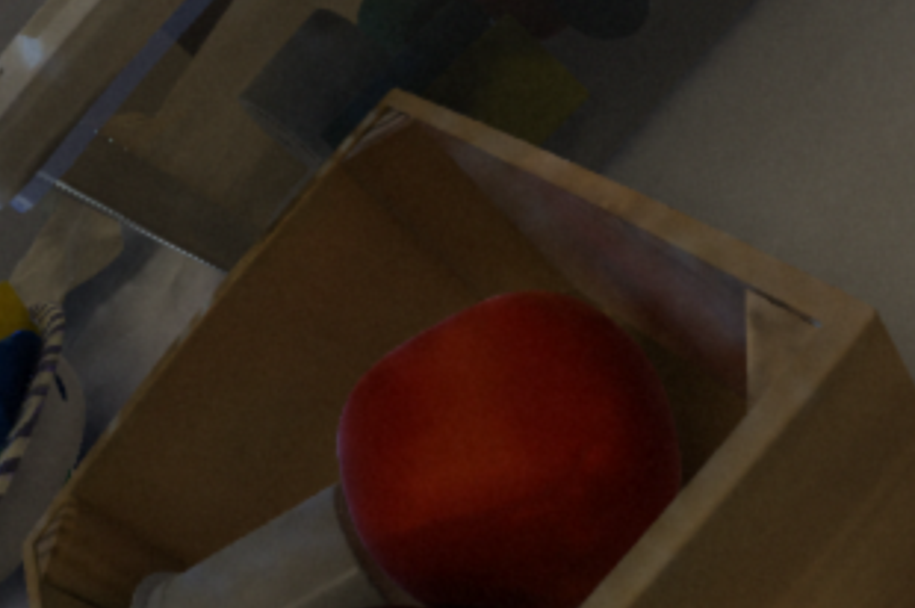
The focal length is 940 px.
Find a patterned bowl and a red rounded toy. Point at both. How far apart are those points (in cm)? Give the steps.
Patterned bowl: at (33, 458), depth ≈ 31.3 cm
Red rounded toy: at (526, 458), depth ≈ 13.5 cm
Difference across the image ≈ 19.5 cm
Depth difference = 31.3 − 13.5 = 17.8 cm
Straight-line distance = √(difference across the image² + depth difference²) = √(19.5² + 17.8²) = 26.4 cm
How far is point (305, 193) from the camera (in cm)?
18.4
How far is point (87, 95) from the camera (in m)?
0.139
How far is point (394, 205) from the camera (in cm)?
19.4
